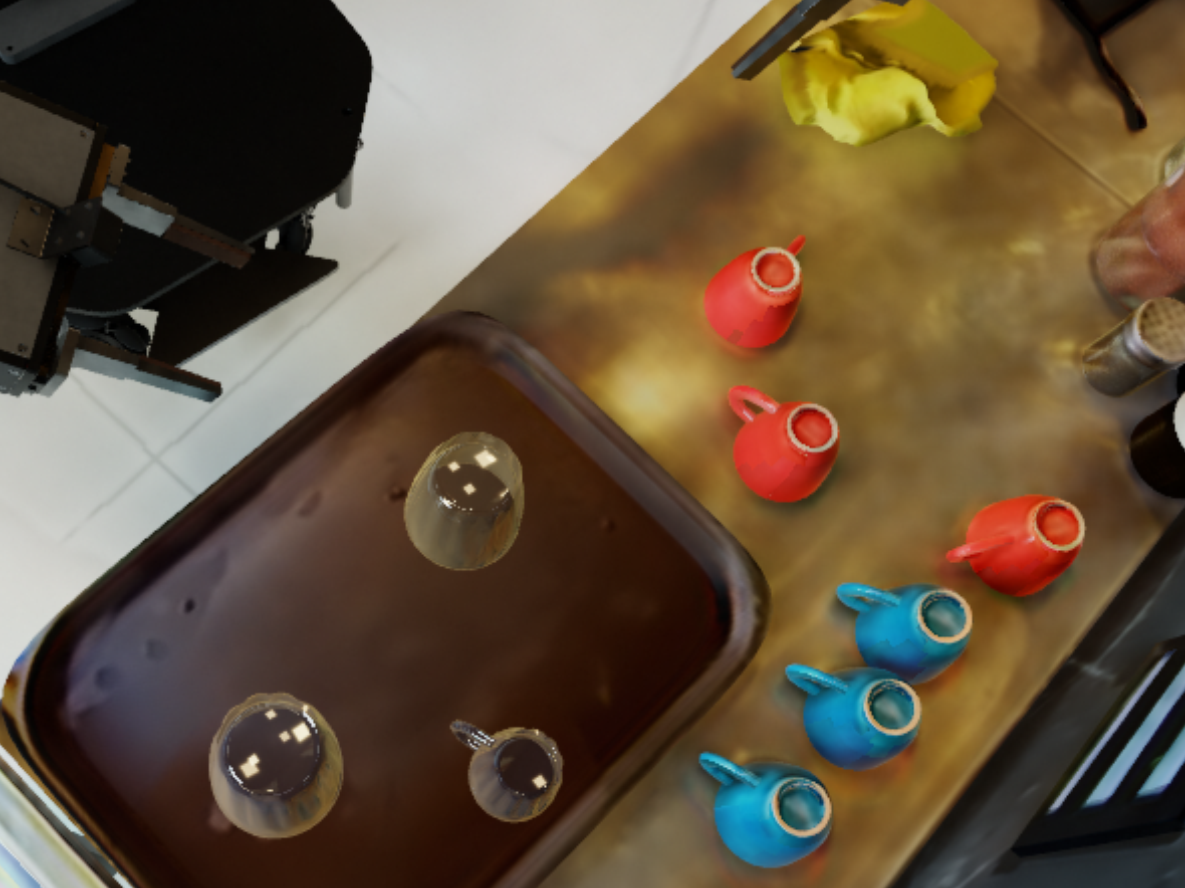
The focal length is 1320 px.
- How far away does the clear drinking glass at column 479, row 525 sit from the point where this was shot (m)? Just the number.
= 0.772
- For a two-finger grasp, how wide is the clear drinking glass at column 479, row 525 (m)? Just the number.
= 0.070
- How far is the clear drinking glass at column 479, row 525 to the small shaker at column 1103, row 352 (m)? Just the number.
= 0.461
- From where this photo was taken, how far away is the small shaker at column 1103, row 352 (m)? Just the number.
= 0.900
